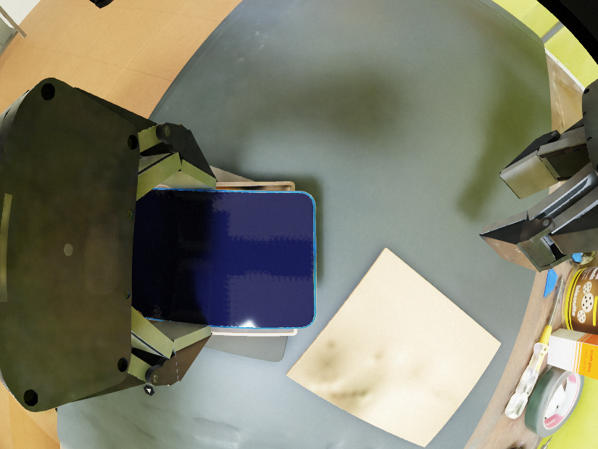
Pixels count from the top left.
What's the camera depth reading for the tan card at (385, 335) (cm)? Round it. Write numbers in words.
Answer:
twenty centimetres
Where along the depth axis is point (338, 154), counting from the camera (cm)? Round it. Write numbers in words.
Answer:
twenty-one centimetres
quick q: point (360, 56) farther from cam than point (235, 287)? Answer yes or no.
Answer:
yes
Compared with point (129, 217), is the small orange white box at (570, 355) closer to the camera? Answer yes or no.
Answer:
no
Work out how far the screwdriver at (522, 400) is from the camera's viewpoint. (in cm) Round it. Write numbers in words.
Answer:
eighteen centimetres
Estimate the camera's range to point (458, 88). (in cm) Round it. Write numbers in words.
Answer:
twenty-three centimetres
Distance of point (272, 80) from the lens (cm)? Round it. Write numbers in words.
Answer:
twenty-two centimetres
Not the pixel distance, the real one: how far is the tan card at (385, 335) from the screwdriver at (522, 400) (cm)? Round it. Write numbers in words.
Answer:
nineteen centimetres
